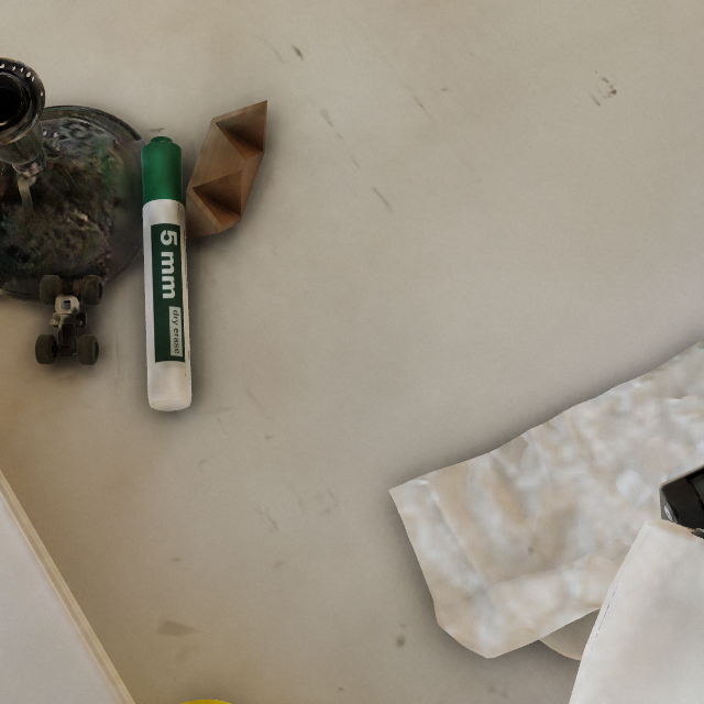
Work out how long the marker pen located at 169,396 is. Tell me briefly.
Probably 9.2 cm.
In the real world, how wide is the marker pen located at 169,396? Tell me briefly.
Something like 1.8 cm.
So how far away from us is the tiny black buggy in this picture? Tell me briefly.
The camera is 64.3 cm from the tiny black buggy.
